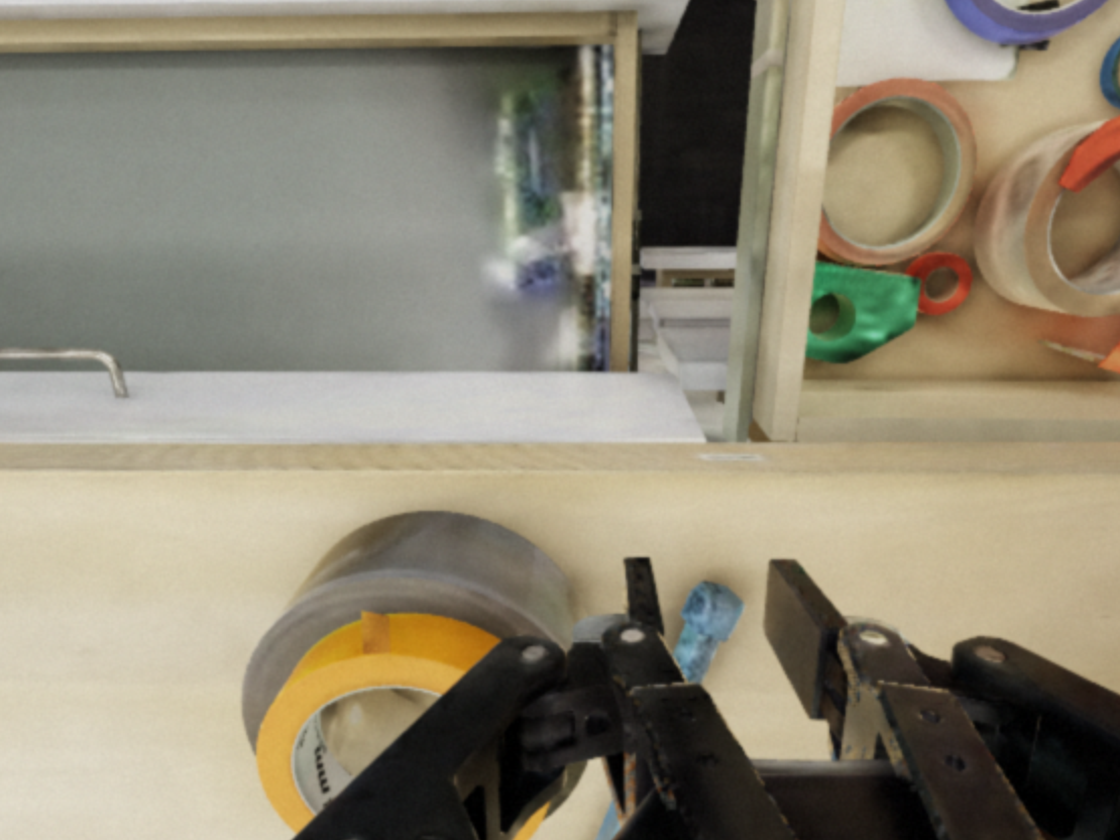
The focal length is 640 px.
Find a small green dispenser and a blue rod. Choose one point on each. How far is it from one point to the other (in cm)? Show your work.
Small green dispenser: pixel (888, 299), depth ≈ 35.0 cm
Blue rod: pixel (695, 649), depth ≈ 26.1 cm
Offset across the image ≈ 20.4 cm
Depth offset = 35.0 - 26.1 = 8.9 cm
Straight-line distance = √(offset across the image² + depth offset²) = √(20.4² + 8.9²) = 22.3 cm
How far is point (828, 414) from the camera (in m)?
0.322
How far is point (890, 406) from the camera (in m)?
0.335
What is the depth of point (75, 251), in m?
0.462
